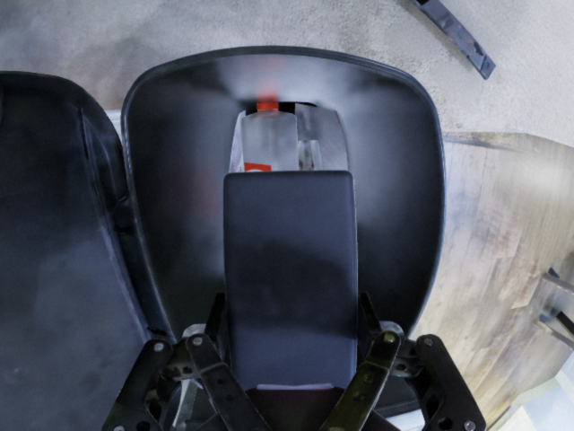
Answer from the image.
Question: Do you think the spot at pixel [536, 229] or the spot at pixel [382, 150] is closer to the camera? Reply in plain English.
Answer: Weighing the spot at pixel [536, 229] against the spot at pixel [382, 150] for camera distance, the nearer is the spot at pixel [382, 150].

Question: Do you think the spot at pixel [56, 243] or the spot at pixel [186, 182] is closer to the camera? Reply in plain English.
Answer: Weighing the spot at pixel [56, 243] against the spot at pixel [186, 182] for camera distance, the nearer is the spot at pixel [56, 243].

Question: Do you think the spot at pixel [361, 269] or the spot at pixel [462, 74] is closer to the camera? Reply in plain English.
Answer: Weighing the spot at pixel [361, 269] against the spot at pixel [462, 74] for camera distance, the nearer is the spot at pixel [361, 269].

